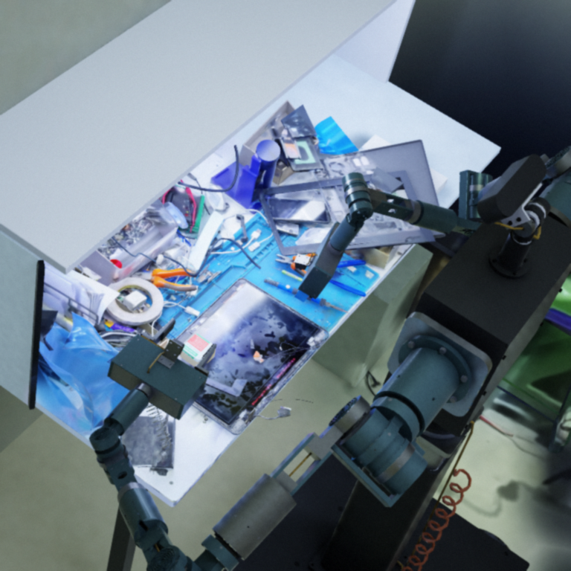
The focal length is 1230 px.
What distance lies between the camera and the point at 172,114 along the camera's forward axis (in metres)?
2.315

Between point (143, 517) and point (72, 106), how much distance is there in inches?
32.69

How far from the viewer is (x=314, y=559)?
279.0 centimetres

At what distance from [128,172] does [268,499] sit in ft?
2.304

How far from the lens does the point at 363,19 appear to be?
2.630 m

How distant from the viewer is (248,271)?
2.699m

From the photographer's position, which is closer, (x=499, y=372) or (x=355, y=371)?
(x=499, y=372)

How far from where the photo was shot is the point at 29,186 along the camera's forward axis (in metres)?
2.123

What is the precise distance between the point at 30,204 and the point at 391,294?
1356 millimetres

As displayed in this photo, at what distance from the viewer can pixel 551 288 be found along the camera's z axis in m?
2.020

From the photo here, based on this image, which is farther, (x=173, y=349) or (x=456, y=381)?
(x=173, y=349)

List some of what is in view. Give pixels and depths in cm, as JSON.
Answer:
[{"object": "black laptop screen panel", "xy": [294, 332], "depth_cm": 259.9}, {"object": "dark square panel", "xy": [299, 154], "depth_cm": 284.9}, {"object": "green plastic stool", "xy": [564, 426], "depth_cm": 341.5}]

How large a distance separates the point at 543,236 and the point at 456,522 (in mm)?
1068

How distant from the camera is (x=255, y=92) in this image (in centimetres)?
240.4

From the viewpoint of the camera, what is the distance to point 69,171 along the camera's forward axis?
2.166 m

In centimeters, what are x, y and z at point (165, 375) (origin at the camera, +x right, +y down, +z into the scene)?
(-20.9, 15.7, 213.2)

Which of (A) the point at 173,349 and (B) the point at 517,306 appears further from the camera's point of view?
(A) the point at 173,349

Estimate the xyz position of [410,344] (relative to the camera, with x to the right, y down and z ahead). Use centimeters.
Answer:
(20.0, 9.5, 196.6)
